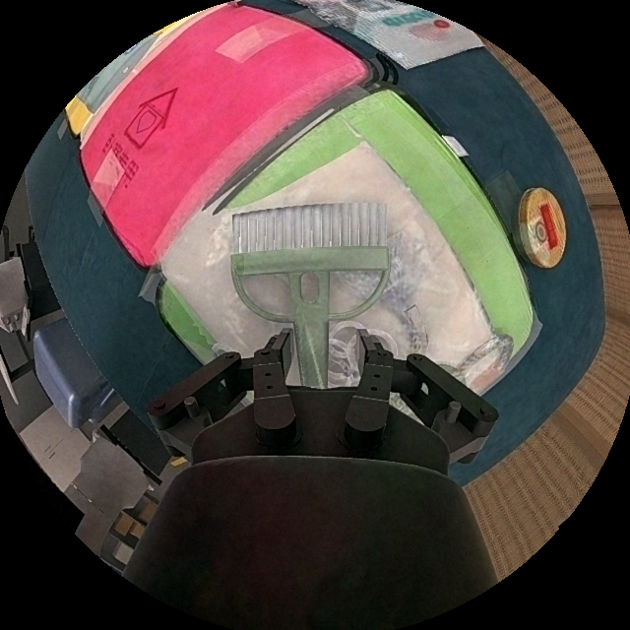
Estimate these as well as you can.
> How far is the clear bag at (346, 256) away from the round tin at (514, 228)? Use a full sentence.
Taking depth into account, the clear bag at (346, 256) and the round tin at (514, 228) are 0.167 meters apart.
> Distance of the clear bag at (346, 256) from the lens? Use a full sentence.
The clear bag at (346, 256) lies at roughly 0.133 meters from the camera.
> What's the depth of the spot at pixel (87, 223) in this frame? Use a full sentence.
The spot at pixel (87, 223) lies at roughly 0.155 meters from the camera.
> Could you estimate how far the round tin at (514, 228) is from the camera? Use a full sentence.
From where the picture was taken, the round tin at (514, 228) is about 0.135 meters away.
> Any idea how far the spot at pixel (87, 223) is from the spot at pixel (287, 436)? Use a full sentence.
The spot at pixel (287, 436) lies at a distance from the spot at pixel (87, 223) of about 0.324 meters.
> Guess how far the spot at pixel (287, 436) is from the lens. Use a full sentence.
The distance from the camera to the spot at pixel (287, 436) comes out to 0.057 meters.
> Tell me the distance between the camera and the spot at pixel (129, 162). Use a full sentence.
The photo places the spot at pixel (129, 162) at a depth of 0.133 meters.
